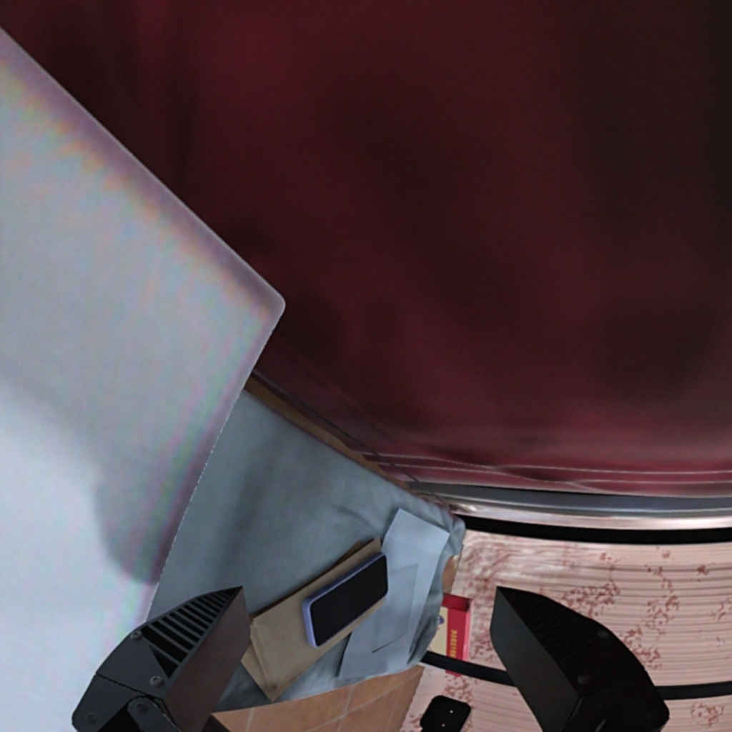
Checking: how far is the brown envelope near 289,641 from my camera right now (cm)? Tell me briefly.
Roughly 31.6 centimetres.
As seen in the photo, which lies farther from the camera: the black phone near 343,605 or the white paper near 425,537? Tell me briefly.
That's the white paper.
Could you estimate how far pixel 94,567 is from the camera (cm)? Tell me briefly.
About 8.6 centimetres.
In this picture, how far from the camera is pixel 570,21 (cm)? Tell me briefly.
It's roughly 12.2 centimetres from the lens.
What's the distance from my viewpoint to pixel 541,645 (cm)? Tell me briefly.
I'd estimate 7.2 centimetres.
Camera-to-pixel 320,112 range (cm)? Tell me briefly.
Somewhere near 25.7 centimetres.
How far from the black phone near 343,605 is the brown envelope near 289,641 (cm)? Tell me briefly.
I get 8.7 centimetres.
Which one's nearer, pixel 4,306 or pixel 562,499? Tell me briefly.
Going with pixel 4,306.
